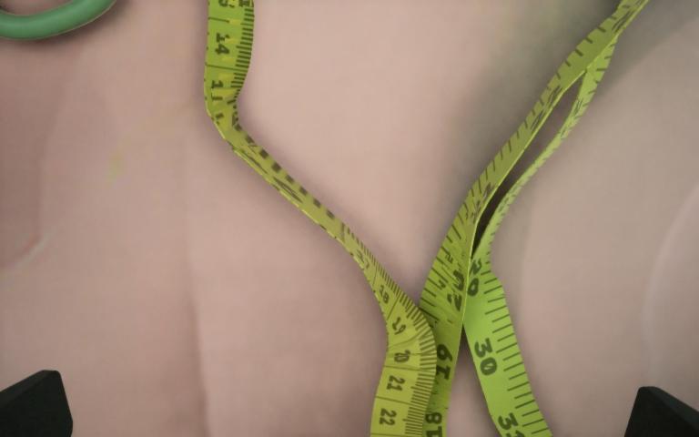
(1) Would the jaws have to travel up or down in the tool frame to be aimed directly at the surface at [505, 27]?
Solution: up
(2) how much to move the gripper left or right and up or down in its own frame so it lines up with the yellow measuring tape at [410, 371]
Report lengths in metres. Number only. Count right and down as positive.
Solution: 0.016, 0.034
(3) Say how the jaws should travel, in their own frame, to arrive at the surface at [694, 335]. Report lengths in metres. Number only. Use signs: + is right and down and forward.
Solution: 0.102, 0.036, 0.068
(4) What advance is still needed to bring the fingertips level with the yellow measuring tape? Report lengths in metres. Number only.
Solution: 0.047
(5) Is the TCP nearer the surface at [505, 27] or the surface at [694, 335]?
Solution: surface at [505, 27]
